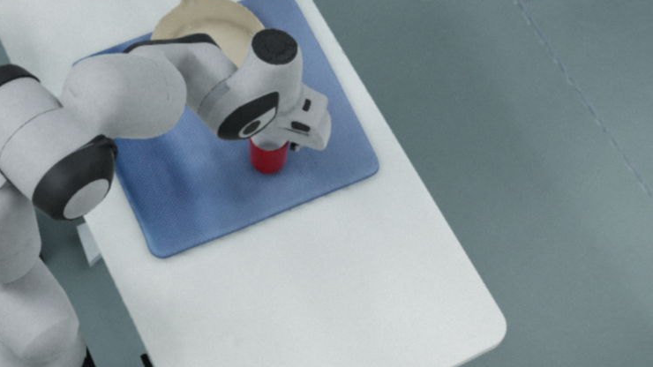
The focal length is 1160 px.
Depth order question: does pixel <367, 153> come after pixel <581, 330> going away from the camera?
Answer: nope
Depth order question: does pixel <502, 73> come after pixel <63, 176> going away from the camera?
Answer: yep
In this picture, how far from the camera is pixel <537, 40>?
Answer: 3.08 m
